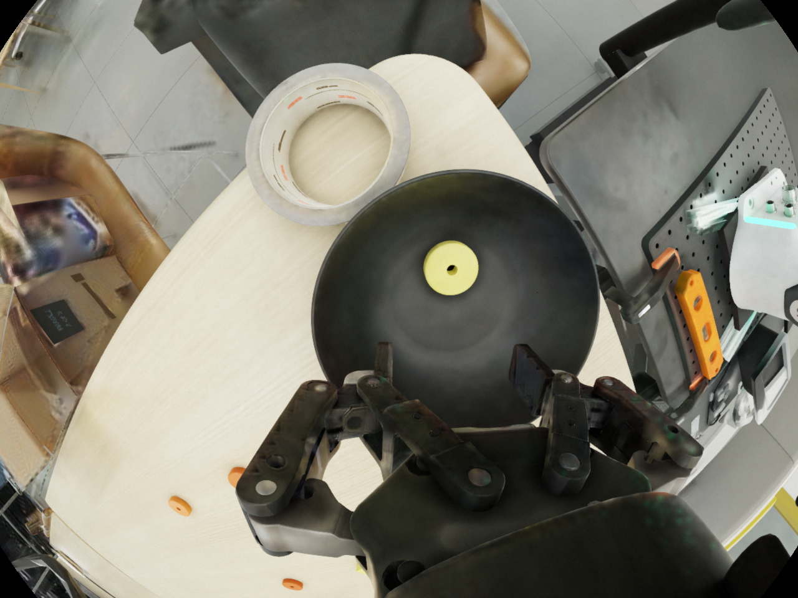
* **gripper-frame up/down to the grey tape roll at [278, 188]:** Up 0.089 m.
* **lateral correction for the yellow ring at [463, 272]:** Right.
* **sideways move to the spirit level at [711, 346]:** Right 0.394 m.
